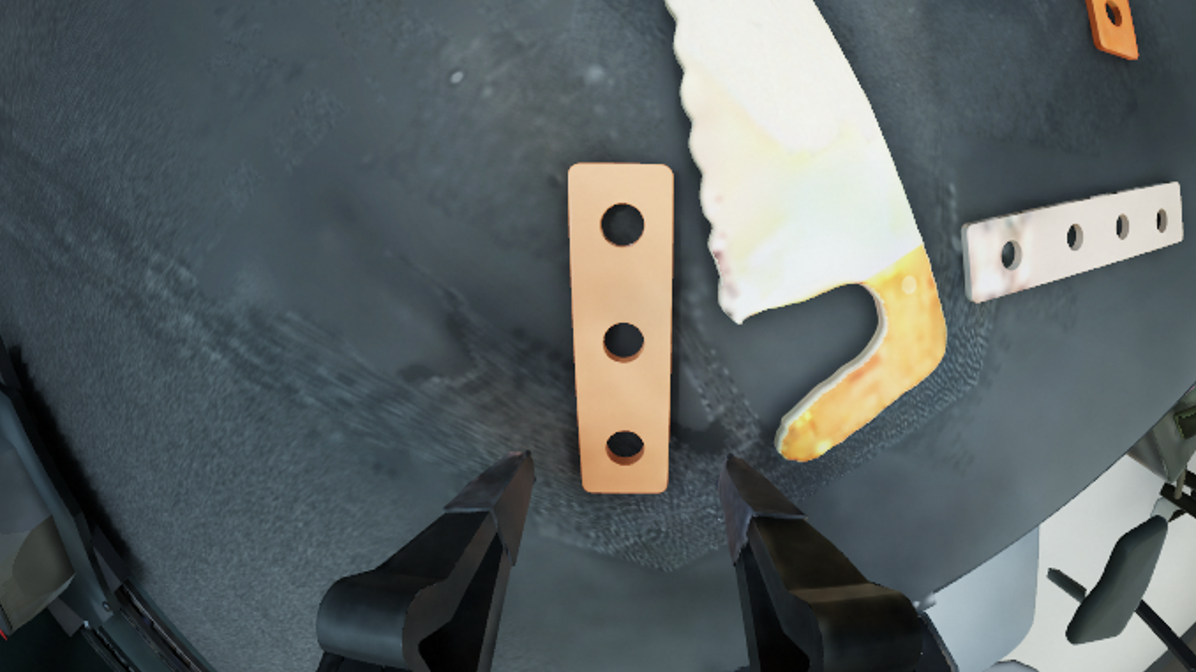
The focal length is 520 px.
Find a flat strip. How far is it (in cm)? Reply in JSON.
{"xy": [607, 297], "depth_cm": 15.4}
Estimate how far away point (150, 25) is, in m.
0.122
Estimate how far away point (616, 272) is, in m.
0.152
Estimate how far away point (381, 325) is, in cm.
16.3
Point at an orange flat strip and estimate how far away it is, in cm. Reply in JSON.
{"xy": [1122, 36], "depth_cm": 11.9}
